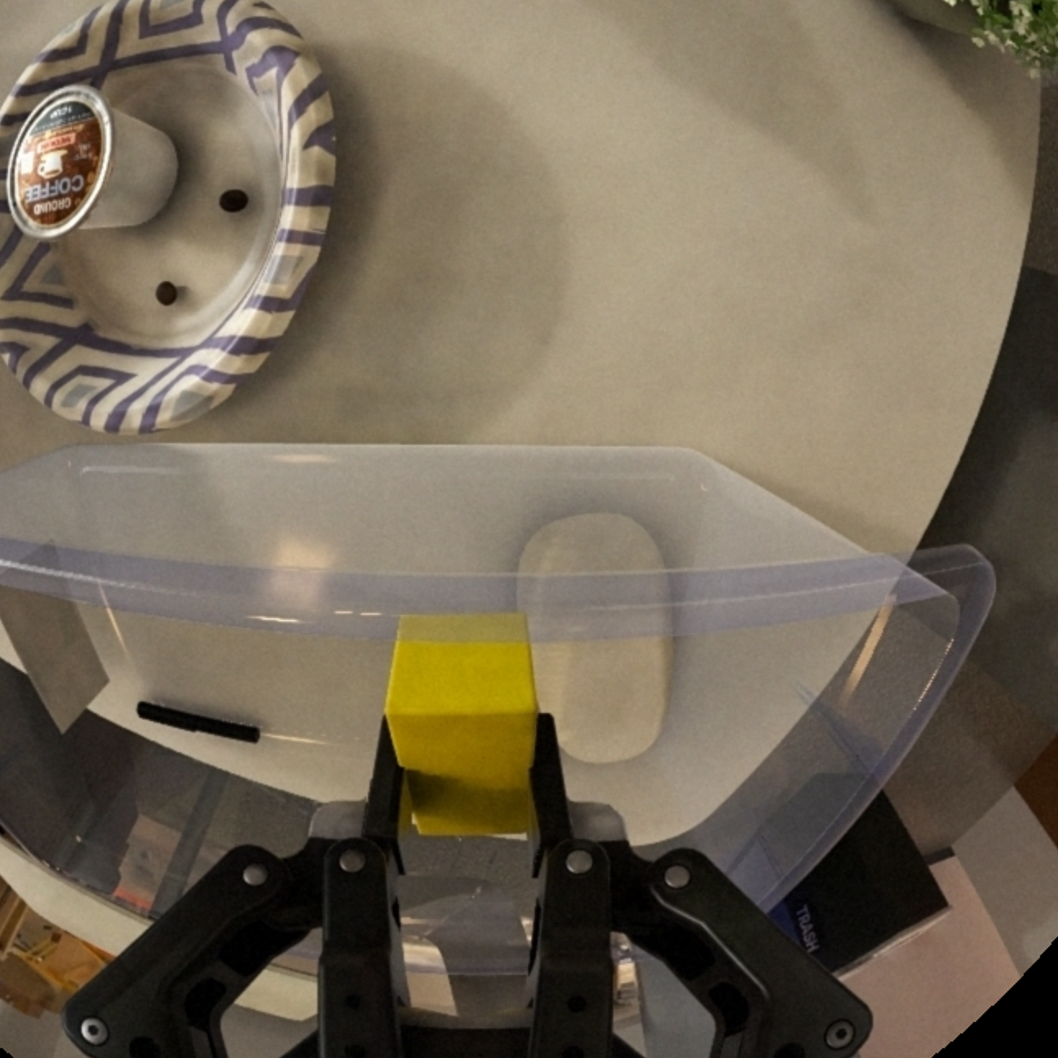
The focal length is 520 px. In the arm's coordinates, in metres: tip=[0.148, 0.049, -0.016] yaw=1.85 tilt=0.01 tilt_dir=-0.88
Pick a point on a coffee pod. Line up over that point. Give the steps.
Coffee pod: pixel (87, 180)
Where the gripper would land: (471, 572)
Offset right in the picture: about -0.106 m
Offset up in the picture: about 0.146 m
Picture right, in the arm's axes = (cos(yaw), sin(yaw)) = (cos(1.85), sin(1.85)) = (-0.276, 0.961)
Picture up, in the arm's axes = (-sin(yaw), cos(yaw)) = (-0.961, -0.276)
Move = offset right * picture right + offset up * picture up = -0.106 * (-0.276, 0.961) + 0.146 * (-0.961, -0.276) = (-0.111, -0.142) m
New position = tip + move = (0.148, 0.049) + (-0.111, -0.142) = (0.037, -0.093) m
Distance to move = sqrt((-0.111)^2 + (-0.142)^2) = 0.180 m
Lined up to begin with (within 0.02 m)? 0.180 >= 0.02, so no
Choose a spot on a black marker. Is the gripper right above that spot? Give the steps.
Black marker: pixel (216, 730)
Where the gripper would land: (471, 572)
Offset right in the picture: about -0.133 m
Offset up in the picture: about -0.102 m
Picture right, in the arm's axes = (cos(yaw), sin(yaw)) = (cos(1.85), sin(1.85)) = (-0.276, 0.961)
Picture up, in the arm's axes = (-sin(yaw), cos(yaw)) = (-0.961, -0.276)
Move = offset right * picture right + offset up * picture up = -0.133 * (-0.276, 0.961) + (-0.102) * (-0.961, -0.276) = (0.135, -0.100) m
New position = tip + move = (0.148, 0.049) + (0.135, -0.100) = (0.283, -0.051) m
Distance to move = sqrt(0.135^2 + (-0.100)^2) = 0.168 m
Lined up (within 0.02 m)? 0.168 >= 0.02, so no
